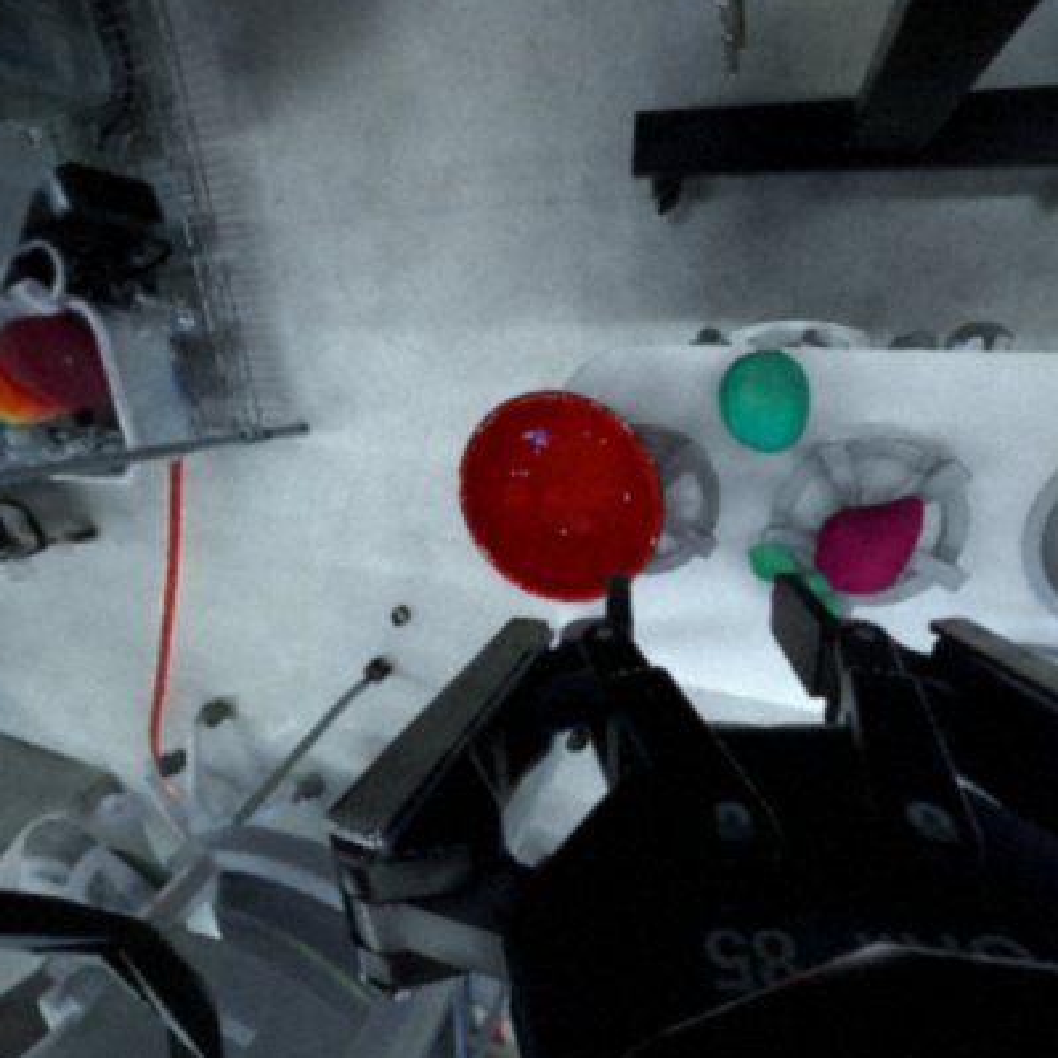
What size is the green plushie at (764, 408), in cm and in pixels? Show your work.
Real size ≈ 6.7 cm
Edge pixels: (764, 350), (764, 453)
Size in the image = 453 − 350 = 103 px
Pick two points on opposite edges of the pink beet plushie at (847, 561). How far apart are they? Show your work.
Real size ≈ 5.6 cm
Edge pixels: (829, 517), (862, 596)
Size in the image = √((862 − 829)² + (596 − 517)²) = 86 px
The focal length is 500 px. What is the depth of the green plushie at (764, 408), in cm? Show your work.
Depth = focal length × real size ÷ size in the image = 500 × 6.7 ÷ 103 = 32.5 cm
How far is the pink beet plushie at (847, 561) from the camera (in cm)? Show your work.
Depth = focal length × real size ÷ size in the image = 500 × 5.6 ÷ 86 = 32.6 cm
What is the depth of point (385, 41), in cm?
78.1
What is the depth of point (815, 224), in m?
0.686
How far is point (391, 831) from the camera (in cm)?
6.7
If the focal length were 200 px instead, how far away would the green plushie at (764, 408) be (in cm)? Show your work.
Depth = focal length × real size ÷ size in the image = 200 × 6.7 ÷ 103 = 13.0 cm
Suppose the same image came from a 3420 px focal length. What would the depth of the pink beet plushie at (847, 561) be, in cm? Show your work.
Depth = focal length × real size ÷ size in the image = 3420 × 5.6 ÷ 86 = 222.7 cm
